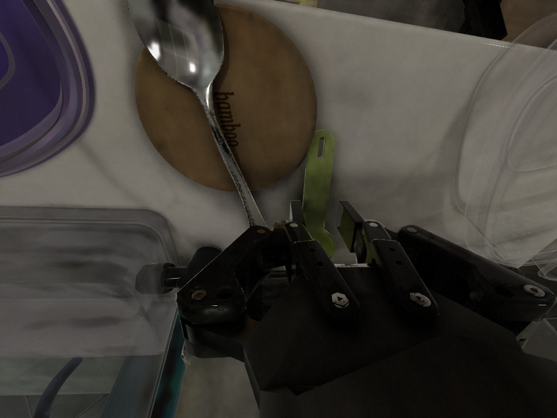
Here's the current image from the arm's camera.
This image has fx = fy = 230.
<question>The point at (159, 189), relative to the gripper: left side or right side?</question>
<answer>Left, judging by the image.</answer>
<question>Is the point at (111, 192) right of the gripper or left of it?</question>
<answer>Left, judging by the image.</answer>
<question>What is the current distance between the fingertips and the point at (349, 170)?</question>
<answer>Roughly 3.8 centimetres.</answer>
